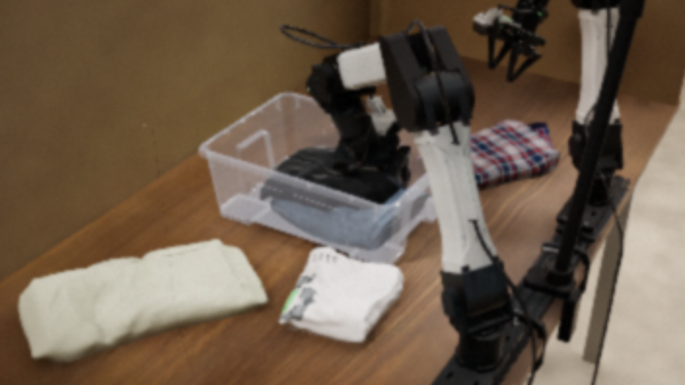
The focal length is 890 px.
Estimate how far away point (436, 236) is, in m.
1.590
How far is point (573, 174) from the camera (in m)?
1.787
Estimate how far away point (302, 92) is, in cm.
202.7
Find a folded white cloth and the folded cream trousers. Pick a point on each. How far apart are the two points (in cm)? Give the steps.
Folded white cloth: pixel (349, 302), depth ≈ 137.2 cm
Folded cream trousers: pixel (201, 280), depth ≈ 139.7 cm
Difference across the image ≈ 23.7 cm
Depth difference = 139.7 - 137.2 = 2.5 cm
Total distance = √(difference across the image² + depth difference²) = √(23.7² + 2.5²) = 23.8 cm
